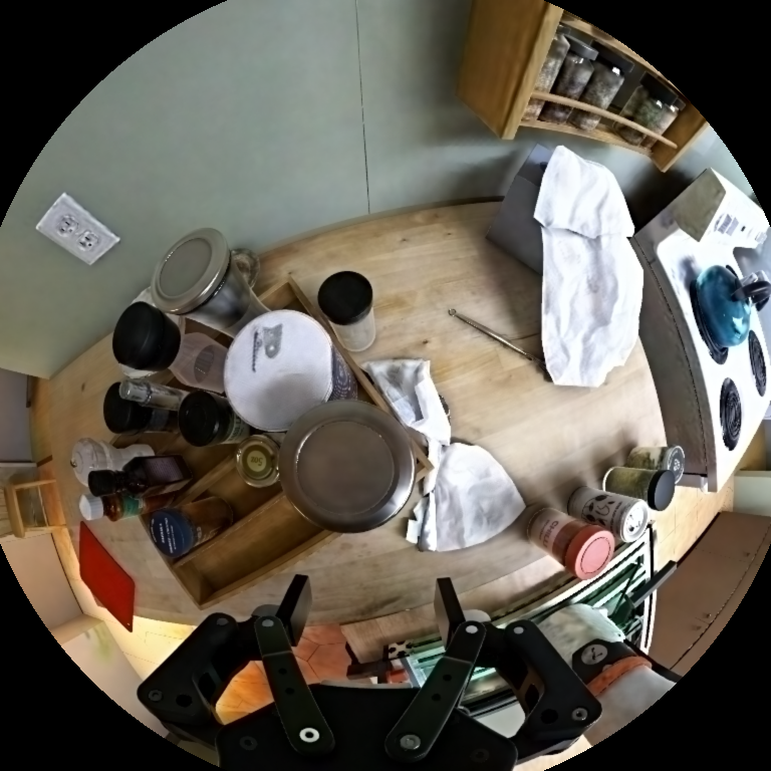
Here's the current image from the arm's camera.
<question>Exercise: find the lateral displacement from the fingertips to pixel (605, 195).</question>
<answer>Probably 251 mm right.</answer>
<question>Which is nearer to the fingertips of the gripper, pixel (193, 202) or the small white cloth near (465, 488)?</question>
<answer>the small white cloth near (465, 488)</answer>
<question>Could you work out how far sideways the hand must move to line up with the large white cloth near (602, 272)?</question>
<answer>I'd say 255 mm right.</answer>
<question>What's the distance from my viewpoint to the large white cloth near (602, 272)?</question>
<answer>It's about 244 mm away.</answer>
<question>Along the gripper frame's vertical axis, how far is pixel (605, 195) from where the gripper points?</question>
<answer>The gripper should go 324 mm up.</answer>
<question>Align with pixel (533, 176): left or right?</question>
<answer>Easy: right.</answer>
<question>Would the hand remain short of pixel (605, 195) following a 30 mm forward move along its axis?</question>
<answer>yes</answer>
